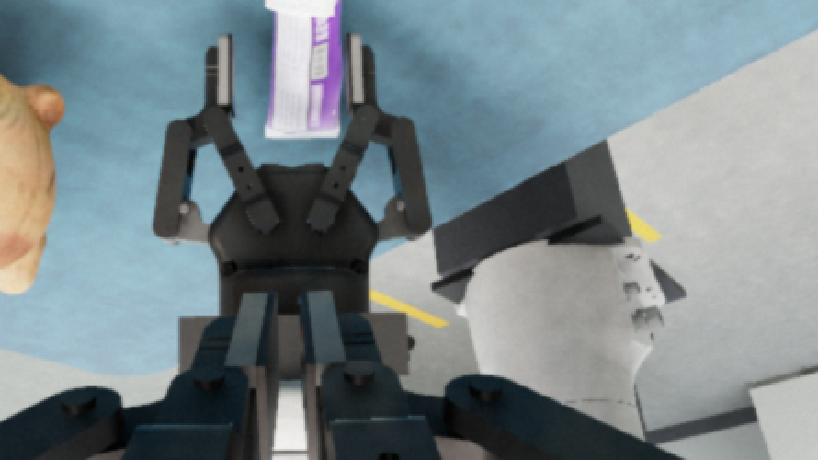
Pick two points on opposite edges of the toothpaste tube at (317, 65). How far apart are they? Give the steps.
True size ≈ 4.0 cm
Endpoints: (272, 63), (343, 67)
Size in the image = √((343 − 272)² + (67 − 63)²) = 71 px
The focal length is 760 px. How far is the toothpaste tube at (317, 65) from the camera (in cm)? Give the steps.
Depth = focal length × true size / size in the image = 760 × 4.0 / 71 = 42.8 cm
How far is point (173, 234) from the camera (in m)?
0.366
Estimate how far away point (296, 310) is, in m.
0.339
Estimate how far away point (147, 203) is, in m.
0.577
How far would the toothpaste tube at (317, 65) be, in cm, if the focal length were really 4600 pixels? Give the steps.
Depth = focal length × true size / size in the image = 4600 × 4.0 / 71 = 259.2 cm
